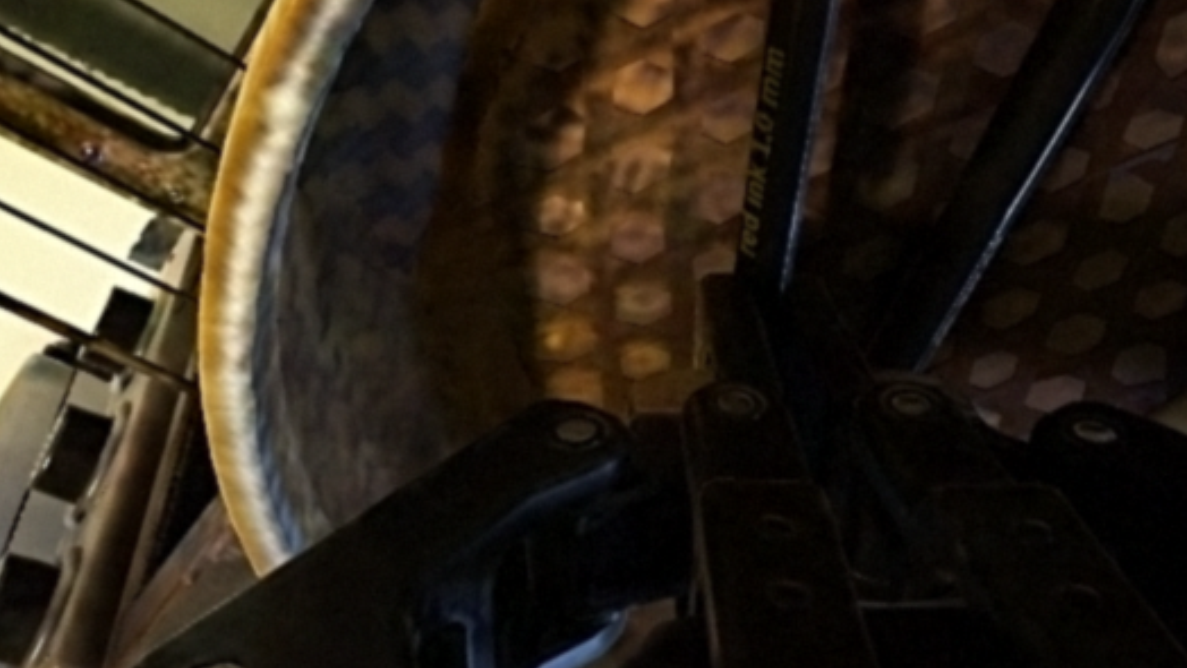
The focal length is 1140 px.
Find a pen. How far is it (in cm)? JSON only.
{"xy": [1049, 84], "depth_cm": 16.0}
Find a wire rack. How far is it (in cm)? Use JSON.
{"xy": [62, 331], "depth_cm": 33.6}
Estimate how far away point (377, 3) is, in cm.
15.0
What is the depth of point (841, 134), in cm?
17.6
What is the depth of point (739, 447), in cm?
11.8
